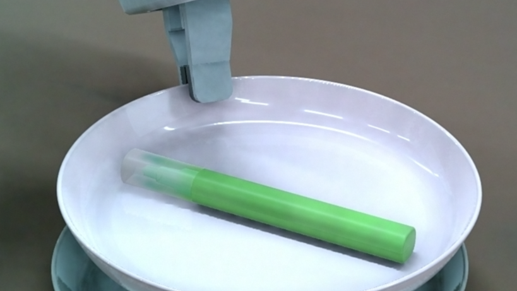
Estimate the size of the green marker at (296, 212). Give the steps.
Physical span ≈ 10.3 cm
Opposite edges: (192, 183), (413, 246)
Apparent span = √((413 − 192)² + (246 − 183)²) = 230 px
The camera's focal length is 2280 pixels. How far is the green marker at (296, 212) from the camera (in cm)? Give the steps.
Depth = focal length × physical span ÷ apparent span = 2280 × 10.3 ÷ 230 = 102.1 cm
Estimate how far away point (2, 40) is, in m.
1.23
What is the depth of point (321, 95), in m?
1.07
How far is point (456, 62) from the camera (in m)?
1.22
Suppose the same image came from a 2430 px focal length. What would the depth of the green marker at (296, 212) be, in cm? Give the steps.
Depth = focal length × physical span ÷ apparent span = 2430 × 10.3 ÷ 230 = 108.8 cm
